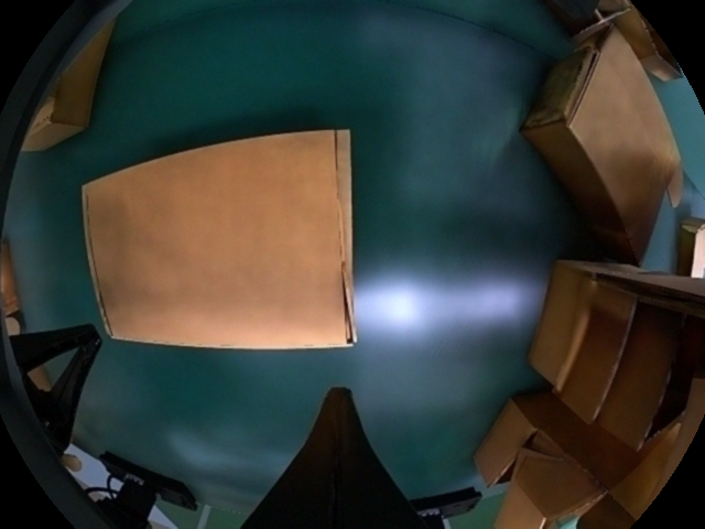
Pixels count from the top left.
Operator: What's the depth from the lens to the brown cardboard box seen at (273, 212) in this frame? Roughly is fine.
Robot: I'd say 12 cm.
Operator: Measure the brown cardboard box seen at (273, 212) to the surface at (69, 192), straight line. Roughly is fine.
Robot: Roughly 26 cm.
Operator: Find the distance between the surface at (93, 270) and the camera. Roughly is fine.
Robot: Close to 12 cm.
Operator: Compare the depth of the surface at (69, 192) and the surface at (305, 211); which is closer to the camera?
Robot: Should be the surface at (305, 211).
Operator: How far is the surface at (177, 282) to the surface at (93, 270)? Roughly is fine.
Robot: Roughly 8 cm.
